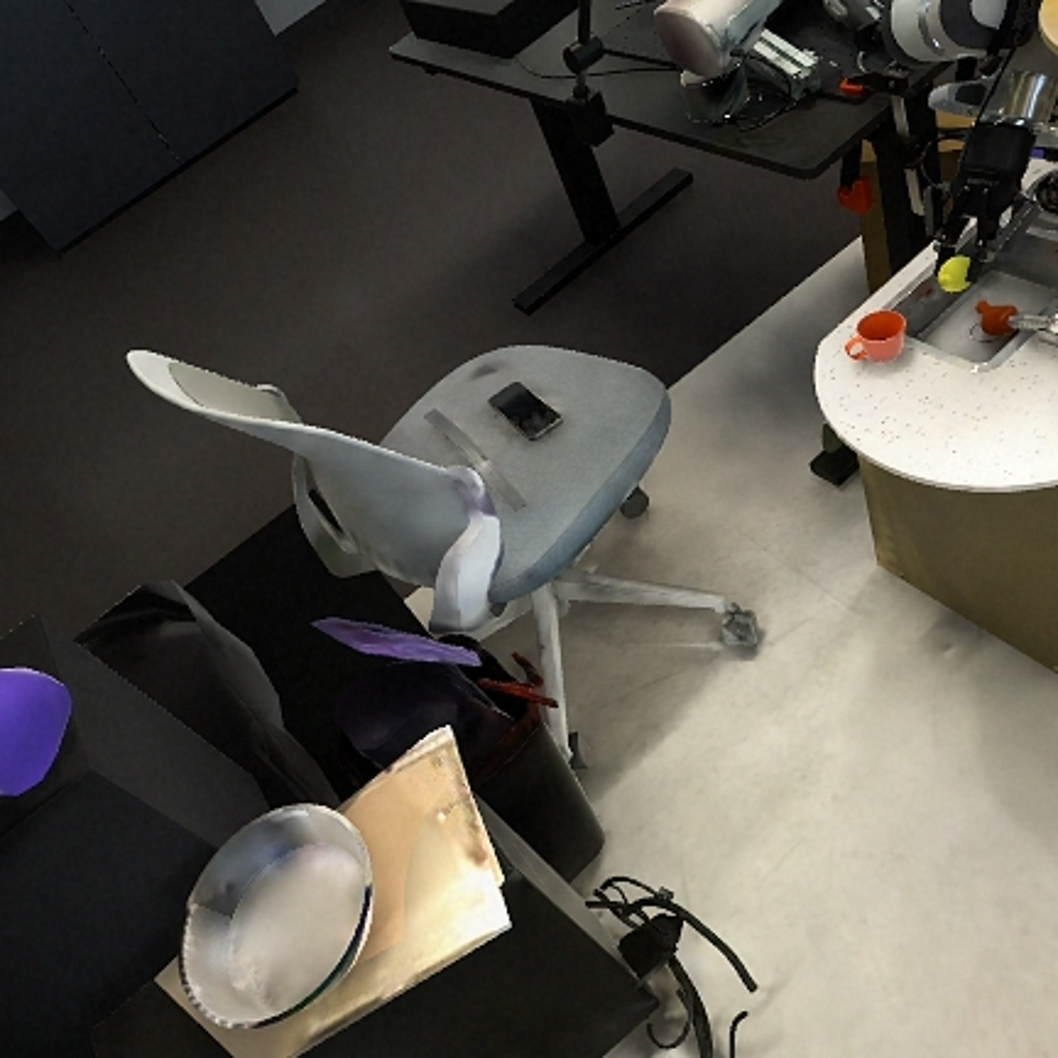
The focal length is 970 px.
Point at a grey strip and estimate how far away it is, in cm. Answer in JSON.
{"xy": [513, 495], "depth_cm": 147.4}
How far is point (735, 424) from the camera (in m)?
2.024
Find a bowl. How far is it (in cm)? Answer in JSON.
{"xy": [275, 929], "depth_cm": 104.2}
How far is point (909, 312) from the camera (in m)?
1.299
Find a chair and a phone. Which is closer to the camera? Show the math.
Chair: at (429, 532), depth ~ 133.9 cm
Phone: at (547, 420), depth ~ 153.9 cm
Comparison: 133.9 < 153.9
Answer: chair
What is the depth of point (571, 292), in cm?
251.2
